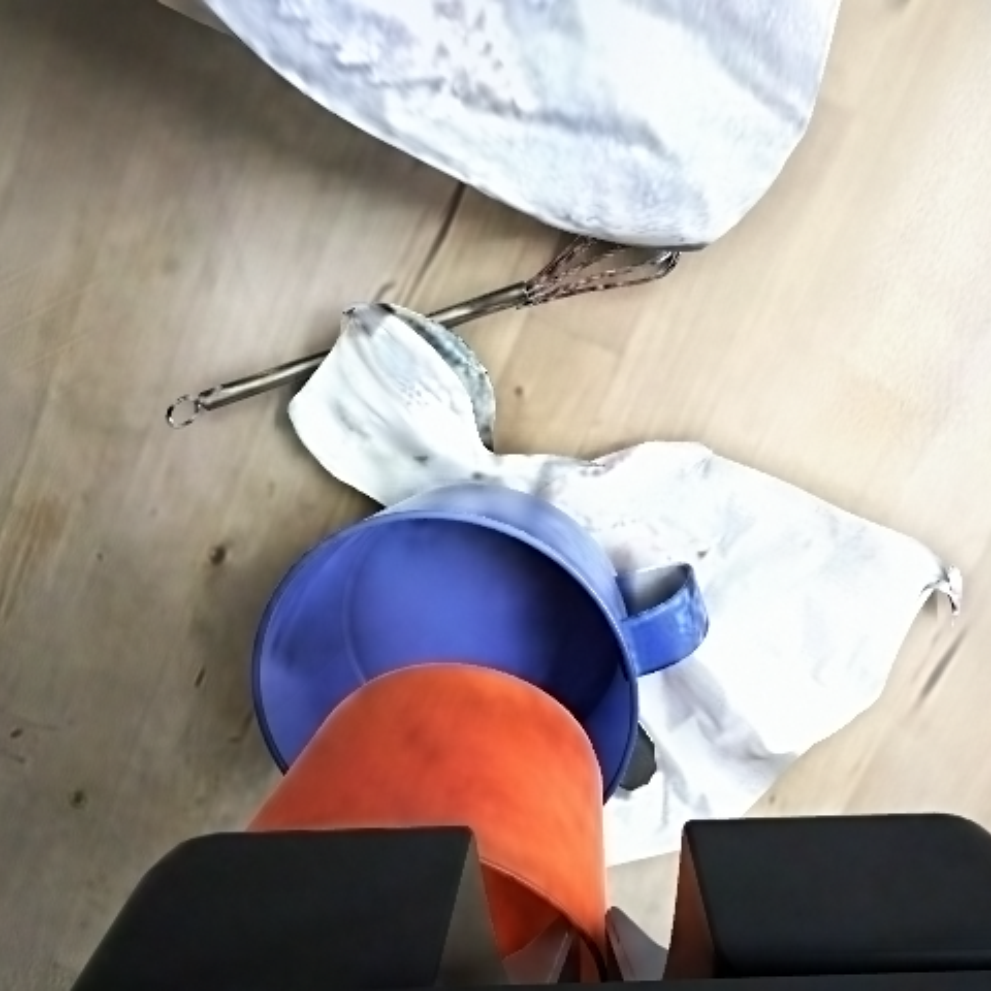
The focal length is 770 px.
How far forward until the jaws are level with the thin metal utensil at pixel (x=525, y=292)?
a: 14.1cm
b: 4.3cm
c: 7.8cm
a
Shift needed to aim at the thin metal utensil at pixel (x=525, y=292), excluding any forward motion?
a: left: 1.8cm, up: 10.1cm
b: left: 1.8cm, down: 10.1cm
a
